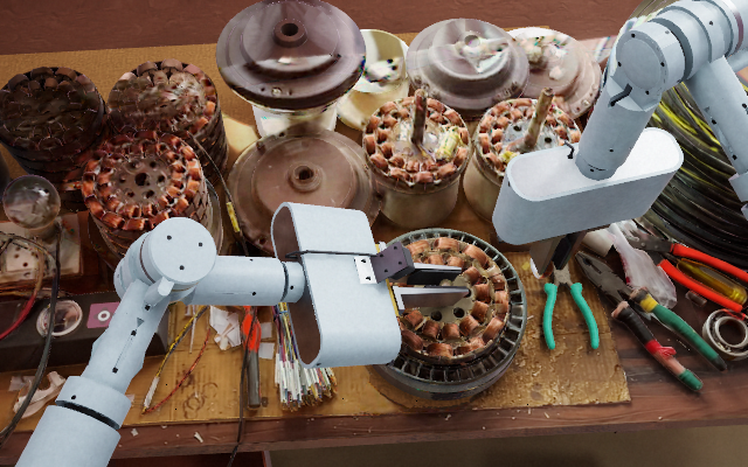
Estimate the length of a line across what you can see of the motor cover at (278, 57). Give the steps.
Actual size ≈ 16.8 cm
Endpoints: (216, 57), (366, 57)
Size in the image = 366 − 216 = 150 px
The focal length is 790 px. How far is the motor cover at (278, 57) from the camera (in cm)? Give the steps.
Distance from the camera = focal length × actual size / size in the image = 790 × 16.8 / 150 = 88.5 cm
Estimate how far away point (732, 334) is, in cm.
89.2
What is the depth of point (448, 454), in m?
1.534
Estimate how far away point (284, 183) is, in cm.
89.3
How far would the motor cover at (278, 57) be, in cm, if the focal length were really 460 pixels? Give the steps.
Distance from the camera = focal length × actual size / size in the image = 460 × 16.8 / 150 = 51.5 cm
